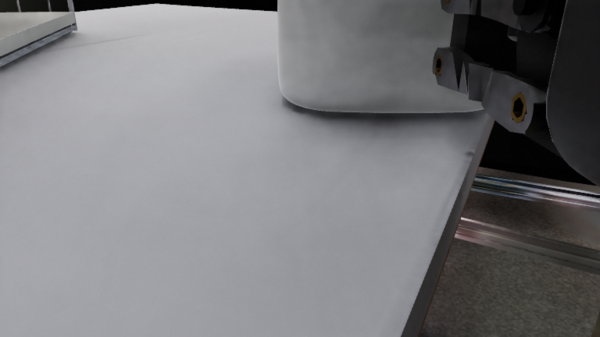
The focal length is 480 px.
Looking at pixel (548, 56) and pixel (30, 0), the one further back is pixel (30, 0).
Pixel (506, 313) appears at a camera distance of 102.7 cm.
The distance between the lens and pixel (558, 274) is 115.9 cm.
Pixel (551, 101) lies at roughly 7.8 cm from the camera.
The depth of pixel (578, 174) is 153.2 cm.
